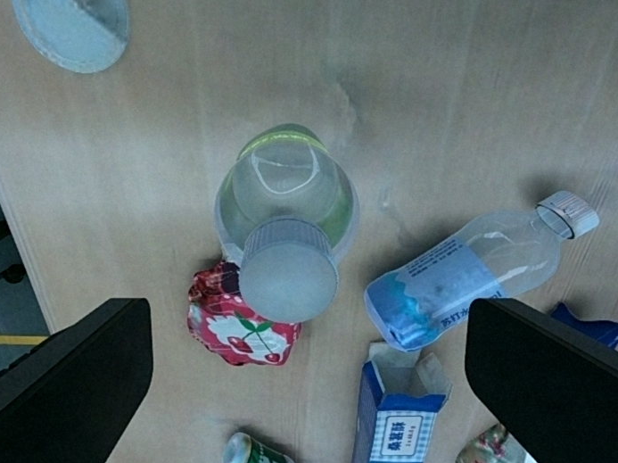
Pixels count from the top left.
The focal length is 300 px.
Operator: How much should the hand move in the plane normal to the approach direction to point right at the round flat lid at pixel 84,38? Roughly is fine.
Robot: 14 cm left and 13 cm up to line up with the round flat lid at pixel 84,38.
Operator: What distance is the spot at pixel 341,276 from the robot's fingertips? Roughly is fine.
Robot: Something like 21 cm.
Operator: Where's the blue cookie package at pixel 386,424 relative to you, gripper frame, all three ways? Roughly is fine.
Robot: Travel 9 cm right, 19 cm down and 18 cm forward.
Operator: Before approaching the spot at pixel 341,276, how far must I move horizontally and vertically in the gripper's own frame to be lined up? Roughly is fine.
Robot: To line the gripper up with the spot at pixel 341,276 in its own frame, it should move 5 cm right and 5 cm down.
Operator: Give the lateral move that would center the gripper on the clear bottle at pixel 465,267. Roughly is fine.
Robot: 13 cm right.
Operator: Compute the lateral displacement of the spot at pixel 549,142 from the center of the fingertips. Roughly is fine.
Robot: My estimate is 20 cm right.
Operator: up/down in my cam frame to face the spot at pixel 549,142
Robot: Needs to go up.
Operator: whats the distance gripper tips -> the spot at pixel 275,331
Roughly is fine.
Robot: I'd put it at 20 cm.
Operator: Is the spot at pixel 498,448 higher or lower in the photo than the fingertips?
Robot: The spot at pixel 498,448 is lower in the photo.
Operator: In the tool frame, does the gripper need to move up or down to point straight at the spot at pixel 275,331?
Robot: In the gripper frame, pointing straight at the spot at pixel 275,331 requires the gripper to move down.
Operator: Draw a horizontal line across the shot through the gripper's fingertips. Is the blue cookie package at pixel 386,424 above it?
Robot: No.
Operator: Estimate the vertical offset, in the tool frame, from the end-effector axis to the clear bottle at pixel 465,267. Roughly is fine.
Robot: The gripper's vertical error to the clear bottle at pixel 465,267, expressed in its own frame, is 3 cm down.
